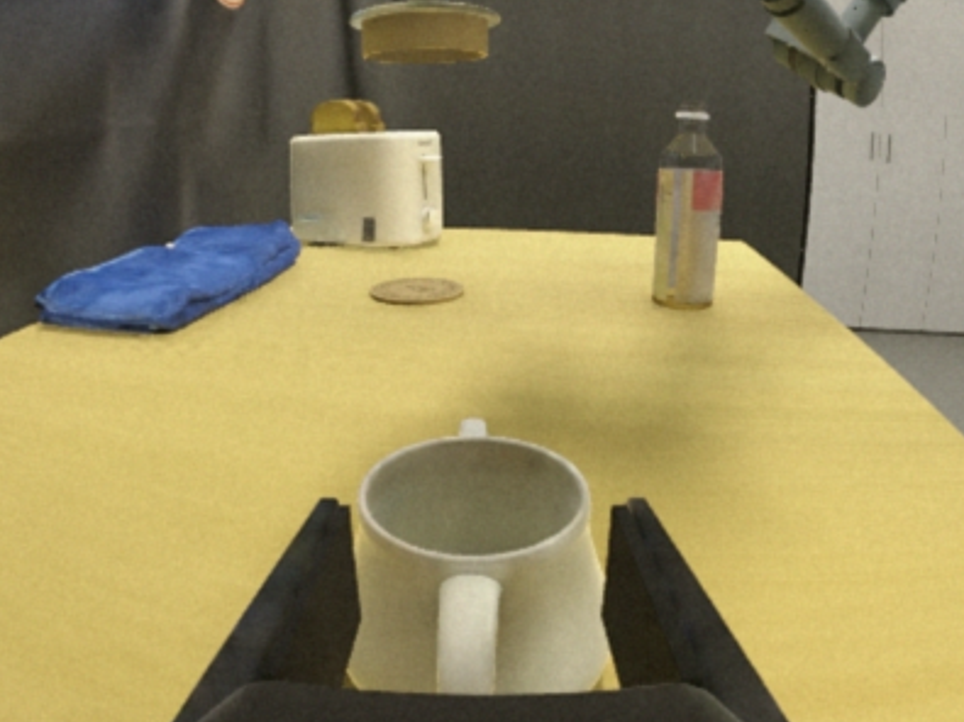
[request] Teleop here, how wide is the white toaster so I can set the jaws?
Options: 0.411 m | 0.254 m | 0.666 m | 0.157 m
[reply] 0.157 m
[request] How far into the scene is the white toaster, counting from the camera?
Options: 0.835 m | 1.463 m | 0.272 m | 0.477 m
[reply] 0.835 m
[request] What's the distance from my viewpoint to the blue folded towel?
Options: 1.646 m | 0.497 m | 0.905 m
[reply] 0.497 m
